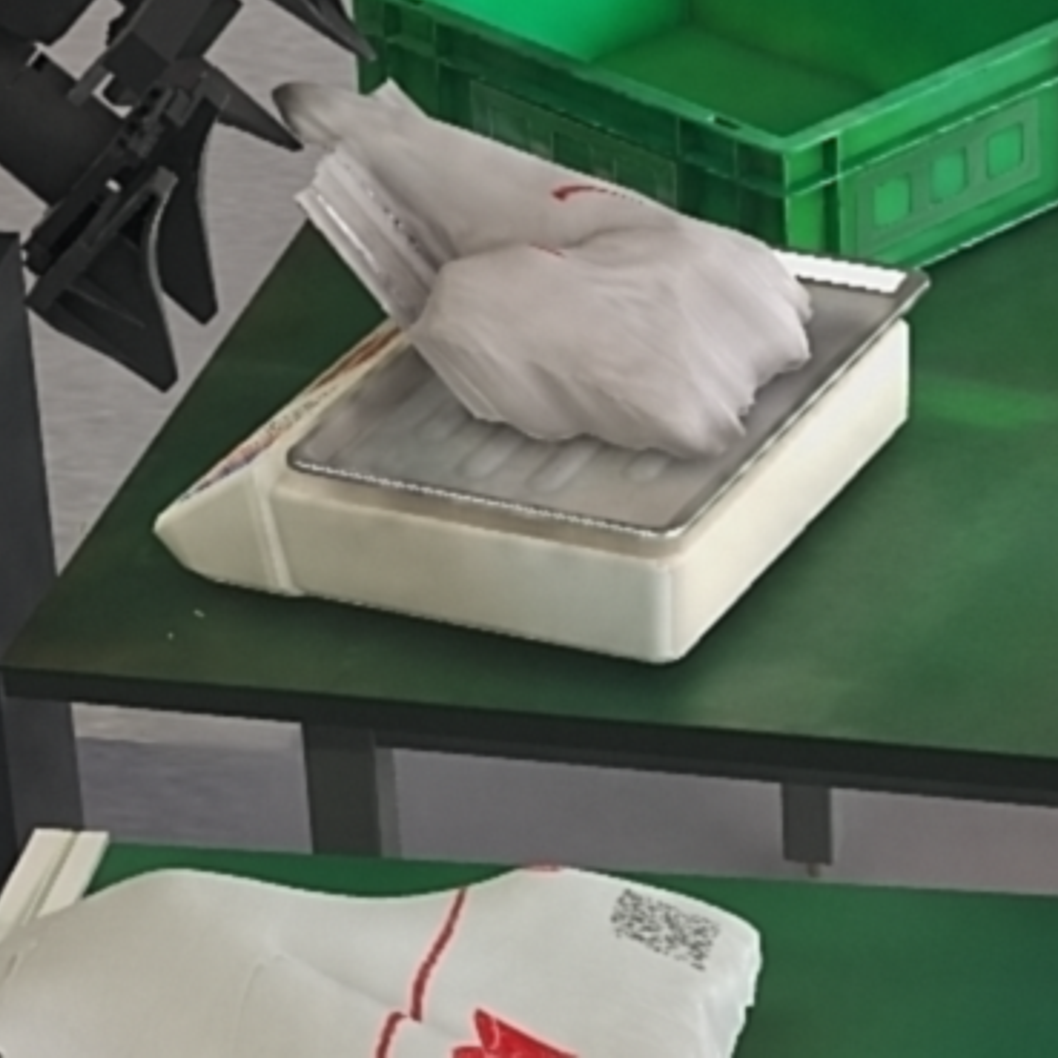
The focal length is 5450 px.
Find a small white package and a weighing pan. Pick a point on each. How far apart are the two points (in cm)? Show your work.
Small white package: at (615, 351), depth ≈ 289.6 cm
Weighing pan: at (417, 414), depth ≈ 295.0 cm
Offset across the image ≈ 11.2 cm
Depth offset = 295.0 - 289.6 = 5.4 cm
Distance = √(offset across the image² + depth offset²) = √(11.2² + 5.4²) = 12.4 cm
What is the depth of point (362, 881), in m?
2.826
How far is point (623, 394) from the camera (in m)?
2.884
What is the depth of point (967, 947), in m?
2.740
